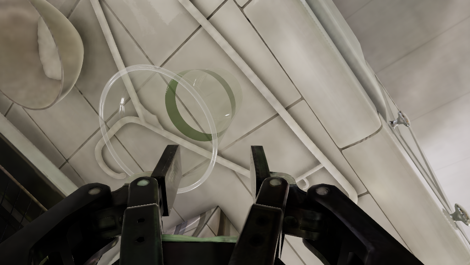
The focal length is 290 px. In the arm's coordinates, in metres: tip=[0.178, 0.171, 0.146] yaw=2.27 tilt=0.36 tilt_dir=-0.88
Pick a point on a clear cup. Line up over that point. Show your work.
Clear cup: pixel (163, 115)
Going straight down, the gripper lands at: (268, 101)
Error right in the picture: about -0.086 m
Error up in the picture: about -0.009 m
Picture right, in the arm's axes = (cos(yaw), sin(yaw)) = (cos(2.27), sin(2.27)) = (-0.644, 0.765)
Picture up, in the arm's axes = (-sin(yaw), cos(yaw)) = (-0.765, -0.644)
Move = error right * picture right + error up * picture up = -0.086 * (-0.644, 0.765) + (-0.009) * (-0.765, -0.644) = (0.062, -0.060) m
New position = tip + move = (0.178, 0.171) + (0.062, -0.060) = (0.240, 0.111) m
Length of the move = sqrt(0.062^2 + (-0.060)^2) = 0.086 m
Lined up before moving (within 0.02 m)? 0.086 >= 0.02, so no
